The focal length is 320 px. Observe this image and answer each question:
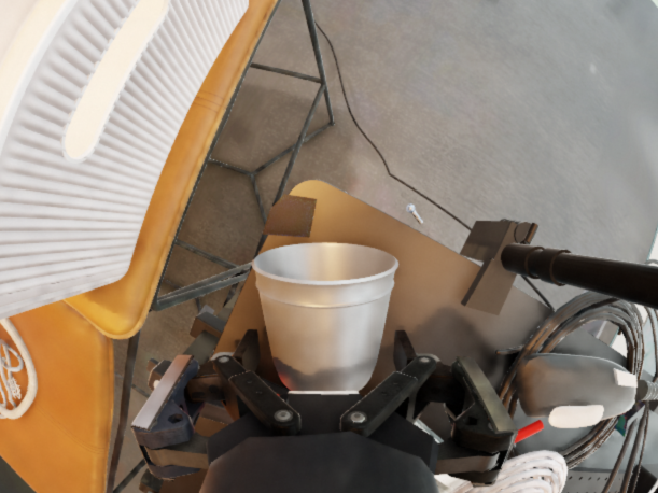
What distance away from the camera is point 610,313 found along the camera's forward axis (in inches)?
7.87

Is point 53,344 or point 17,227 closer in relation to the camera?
point 17,227

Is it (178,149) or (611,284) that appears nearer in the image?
(611,284)

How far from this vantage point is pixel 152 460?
91mm

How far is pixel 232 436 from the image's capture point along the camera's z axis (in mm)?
96

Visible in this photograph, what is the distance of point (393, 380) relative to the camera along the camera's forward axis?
0.404ft

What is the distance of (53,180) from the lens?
10.9 cm

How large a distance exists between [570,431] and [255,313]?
0.334 m

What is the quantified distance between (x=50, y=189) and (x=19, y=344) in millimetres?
318

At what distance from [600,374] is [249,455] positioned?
259 mm

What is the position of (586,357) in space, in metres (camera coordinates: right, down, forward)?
(0.193, 0.085, 0.177)

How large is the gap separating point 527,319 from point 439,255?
0.313 feet

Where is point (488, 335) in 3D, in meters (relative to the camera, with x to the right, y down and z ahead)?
(0.120, 0.067, 0.216)

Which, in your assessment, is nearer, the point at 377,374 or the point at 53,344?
the point at 377,374

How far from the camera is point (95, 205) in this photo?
150 millimetres

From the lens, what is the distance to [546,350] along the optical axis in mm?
200

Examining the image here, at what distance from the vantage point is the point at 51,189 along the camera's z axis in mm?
108
